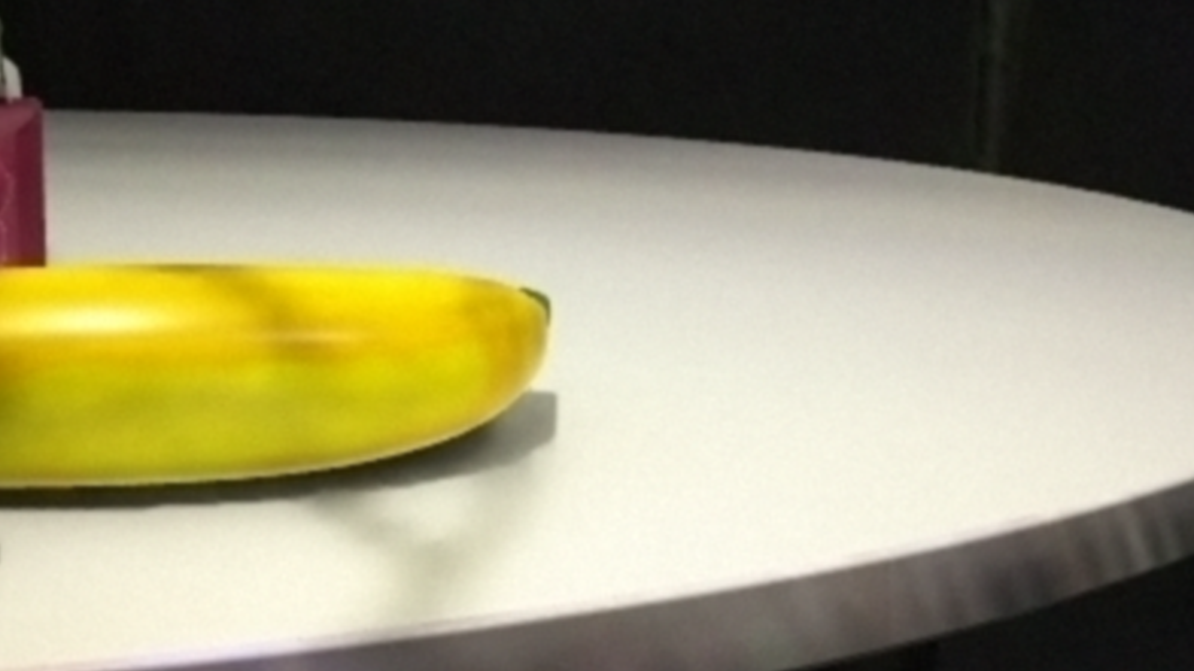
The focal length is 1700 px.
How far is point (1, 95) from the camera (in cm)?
39.8
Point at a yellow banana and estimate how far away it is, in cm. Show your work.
Pixel: (478, 344)
Edges: (243, 264), (243, 475)
Span in the image = 475 − 264 = 211 px
True span ≈ 3.4 cm
Distance from the camera = focal length × true span ÷ span in the image = 1700 × 3.4 ÷ 211 = 27.4 cm
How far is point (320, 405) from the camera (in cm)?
26.8
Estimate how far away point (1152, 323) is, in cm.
45.1
